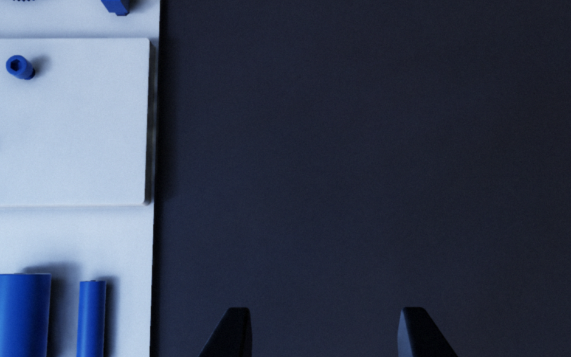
The camera is separated from the small blue cylinder @ (24,65) by 35 cm.
Checking point (38,2) against the large blue cylinder @ (11,313), the farther from the camera turns out to be point (38,2).
Measured point to point, the thin blue rod @ (93,301) and the small blue cylinder @ (24,65) are 15 cm apart.
Point (549,230) and point (357,48) sit about 17 cm from each other.
The estimated depth of point (357,48) from the camera is 38 cm.
distance from point (84,109) to the large blue cylinder @ (11,313) is roughly 13 cm
